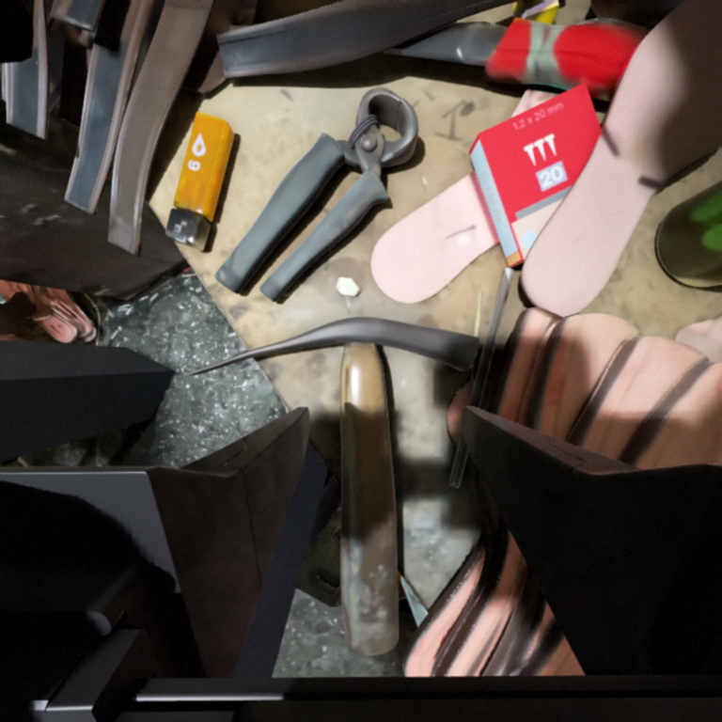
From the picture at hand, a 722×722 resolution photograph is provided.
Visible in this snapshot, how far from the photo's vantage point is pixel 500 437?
3.25 inches

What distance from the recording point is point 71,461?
0.694m

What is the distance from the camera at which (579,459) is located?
6.3 centimetres

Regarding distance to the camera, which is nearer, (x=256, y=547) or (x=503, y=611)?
(x=256, y=547)

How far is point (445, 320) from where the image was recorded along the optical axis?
0.168 m

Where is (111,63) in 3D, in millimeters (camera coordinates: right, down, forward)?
(-141, -169, 150)

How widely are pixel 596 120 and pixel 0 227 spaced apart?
26.10 inches

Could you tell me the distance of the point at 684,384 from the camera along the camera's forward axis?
13.2 centimetres

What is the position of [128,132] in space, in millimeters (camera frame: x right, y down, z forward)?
(-136, -134, 155)

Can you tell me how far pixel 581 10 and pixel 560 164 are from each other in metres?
0.115

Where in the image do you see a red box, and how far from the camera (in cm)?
(557, 142), 15.1 cm

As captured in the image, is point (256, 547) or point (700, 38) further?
point (700, 38)

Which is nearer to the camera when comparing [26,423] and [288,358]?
[288,358]

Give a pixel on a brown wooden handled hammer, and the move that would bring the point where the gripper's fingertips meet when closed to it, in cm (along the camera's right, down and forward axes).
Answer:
[368,455], offset (-0.6, 2.8, 3.4)

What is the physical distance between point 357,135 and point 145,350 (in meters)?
0.789

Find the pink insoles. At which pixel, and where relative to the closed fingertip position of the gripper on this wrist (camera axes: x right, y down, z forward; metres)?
[577, 244], offset (0.112, -0.090, 0.038)

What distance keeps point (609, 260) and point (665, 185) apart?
0.266 ft

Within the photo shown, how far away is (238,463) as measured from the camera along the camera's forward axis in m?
0.061

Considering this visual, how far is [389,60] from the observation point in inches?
6.58

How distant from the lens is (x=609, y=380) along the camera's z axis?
0.428 ft
